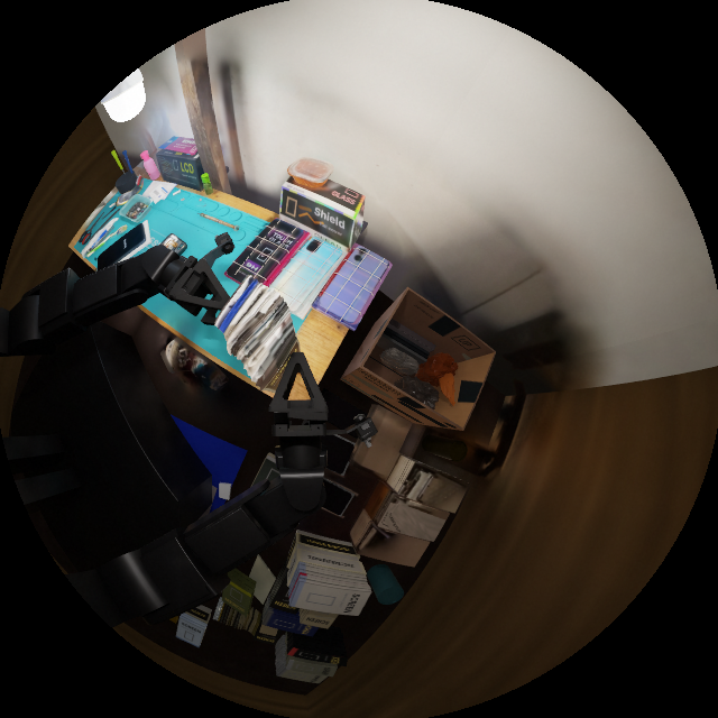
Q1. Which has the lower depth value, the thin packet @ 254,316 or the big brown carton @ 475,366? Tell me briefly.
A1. The thin packet is nearer the lens.

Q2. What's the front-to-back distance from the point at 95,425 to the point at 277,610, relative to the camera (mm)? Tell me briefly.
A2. I'd say 146 millimetres.

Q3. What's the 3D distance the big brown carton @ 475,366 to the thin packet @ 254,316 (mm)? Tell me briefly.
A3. 523 millimetres or so.

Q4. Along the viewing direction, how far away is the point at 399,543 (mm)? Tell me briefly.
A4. Somewhere near 532 millimetres.

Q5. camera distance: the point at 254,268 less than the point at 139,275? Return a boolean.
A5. False

